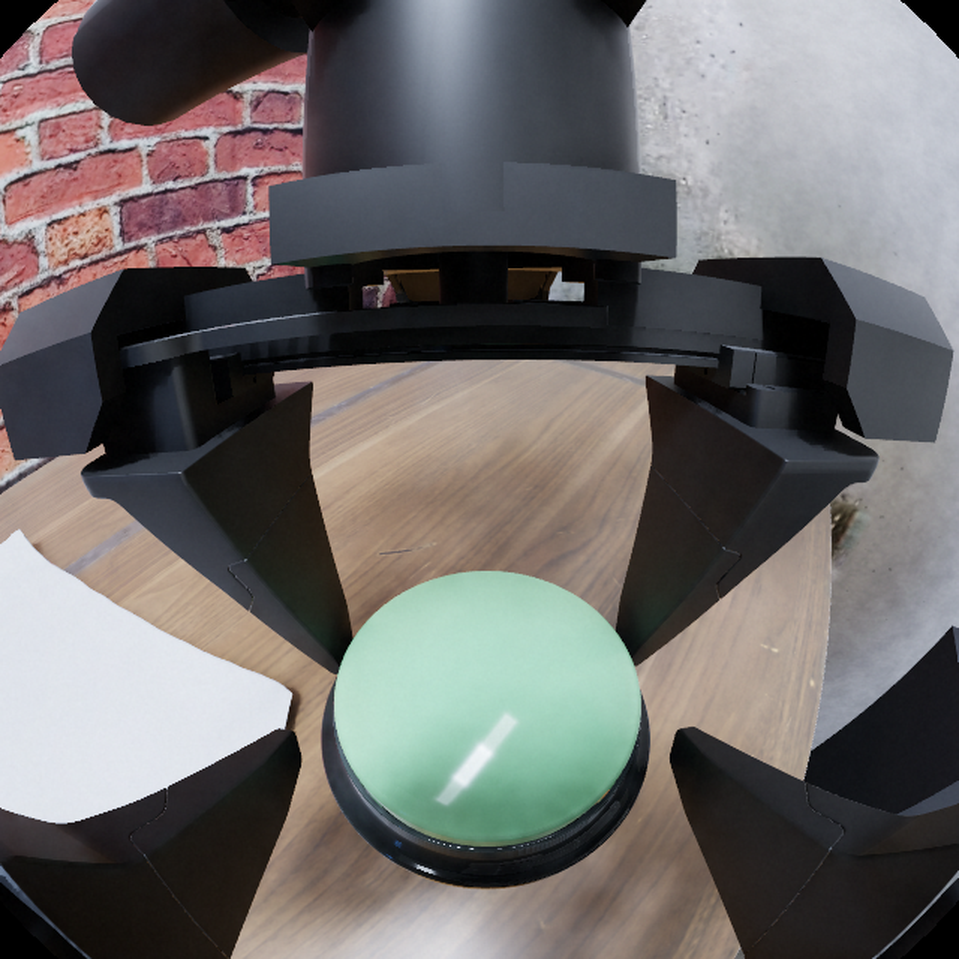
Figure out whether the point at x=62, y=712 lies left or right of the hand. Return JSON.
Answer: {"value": "left"}
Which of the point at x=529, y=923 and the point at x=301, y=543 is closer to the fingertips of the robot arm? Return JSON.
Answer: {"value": "point at x=301, y=543"}
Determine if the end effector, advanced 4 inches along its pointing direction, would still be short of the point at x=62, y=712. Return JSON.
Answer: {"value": false}
